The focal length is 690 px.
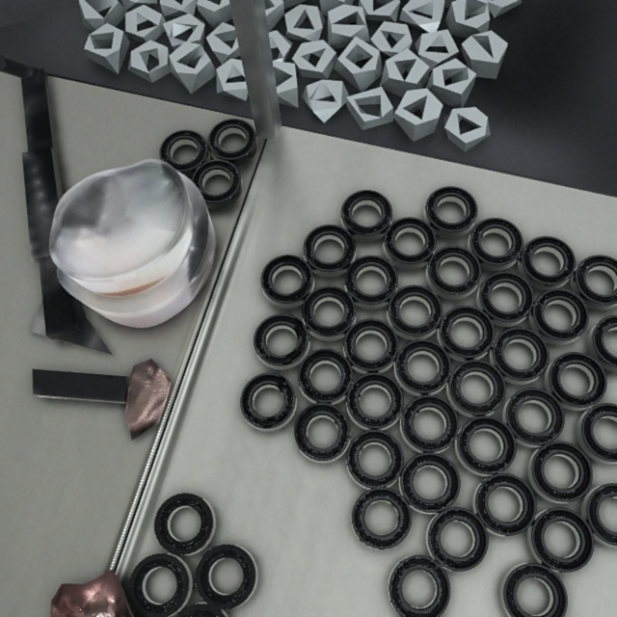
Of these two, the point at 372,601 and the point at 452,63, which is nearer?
the point at 372,601

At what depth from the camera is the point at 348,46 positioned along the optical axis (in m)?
1.084

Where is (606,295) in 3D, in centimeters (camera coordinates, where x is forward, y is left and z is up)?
(91.7, -39.6, 1.7)

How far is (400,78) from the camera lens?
1060mm

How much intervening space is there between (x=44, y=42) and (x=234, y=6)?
0.516 meters

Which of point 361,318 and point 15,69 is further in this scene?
point 15,69

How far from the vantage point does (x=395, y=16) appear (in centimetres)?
113.6

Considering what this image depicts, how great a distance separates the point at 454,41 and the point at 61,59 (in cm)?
64.8

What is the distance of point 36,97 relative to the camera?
1.076 metres

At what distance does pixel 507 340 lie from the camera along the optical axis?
35.51 inches

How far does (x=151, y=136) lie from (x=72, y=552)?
60.6cm

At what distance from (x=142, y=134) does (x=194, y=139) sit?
0.305ft

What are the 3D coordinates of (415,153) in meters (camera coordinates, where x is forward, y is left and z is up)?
(1.054, -0.164, 0.236)

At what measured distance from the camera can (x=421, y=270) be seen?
3.165 ft

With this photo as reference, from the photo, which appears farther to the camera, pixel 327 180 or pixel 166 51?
pixel 166 51

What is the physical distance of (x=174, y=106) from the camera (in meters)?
1.080

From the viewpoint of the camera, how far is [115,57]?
43.68 inches
